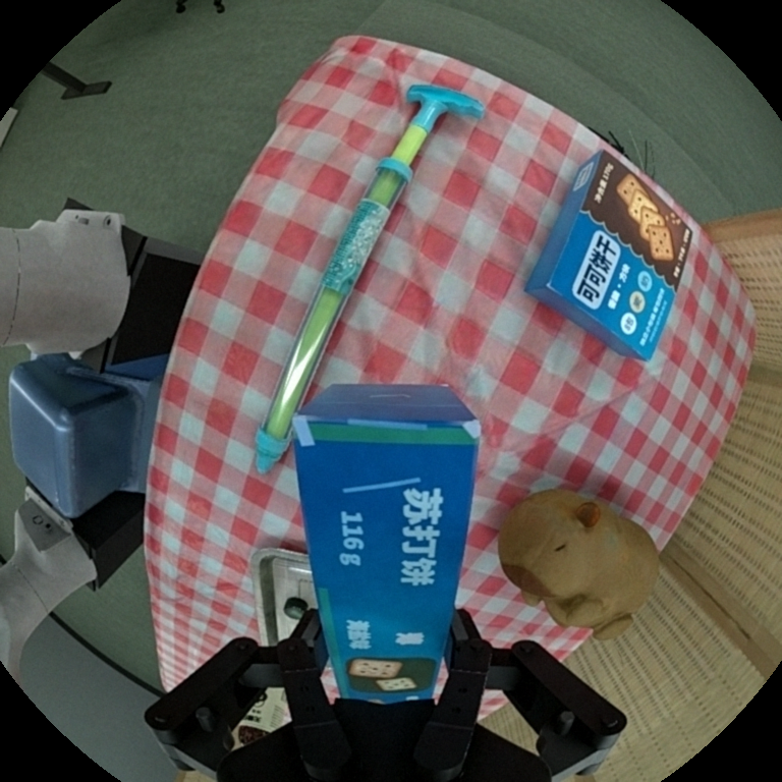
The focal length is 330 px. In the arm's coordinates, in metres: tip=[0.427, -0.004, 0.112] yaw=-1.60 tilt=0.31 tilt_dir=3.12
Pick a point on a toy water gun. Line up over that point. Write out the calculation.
Toy water gun: at (312, 348)
Going straight down, the gripper lands at: (387, 588)
Error right in the image ≈ -0.061 m
Error up in the image ≈ 0.117 m
Image right, in the arm's axes = (cos(yaw), sin(yaw)) = (cos(-1.60), sin(-1.60)) = (-0.029, -1.000)
Image up, in the arm's axes = (-sin(yaw), cos(yaw)) = (1.000, -0.029)
Move = error right × image right + error up × image up = -0.061 × (-0.029, -1.000) + 0.117 × (1.000, -0.029) = (0.119, 0.058) m
Target = tip + move = (0.427, -0.004) + (0.119, 0.058) = (0.546, 0.054) m
Distance to move = √(0.119² + 0.058²) = 0.132 m
Lined up before moving (within 0.02 m)? 0.132 ≥ 0.02, so no
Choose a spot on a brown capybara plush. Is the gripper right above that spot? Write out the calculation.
Brown capybara plush: at (590, 570)
Going straight down, the gripper lands at: (387, 588)
Error right in the image ≈ 0.170 m
Error up in the image ≈ -0.054 m, ignoring height (the point only appears above the landing spot because of the viewpoint)
Image right, in the arm's axes = (cos(yaw), sin(yaw)) = (cos(-1.60), sin(-1.60)) = (-0.029, -1.000)
Image up, in the arm's axes = (-sin(yaw), cos(yaw)) = (1.000, -0.029)
Move = error right × image right + error up × image up = 0.170 × (-0.029, -1.000) + (-0.054) × (1.000, -0.029) = (-0.059, -0.168) m
Target = tip + move = (0.427, -0.004) + (-0.059, -0.168) = (0.368, -0.172) m
Distance to move = √((-0.059)² + (-0.168)²) = 0.178 m
Lined up (within 0.02 m)? 0.178 ≥ 0.02, so no
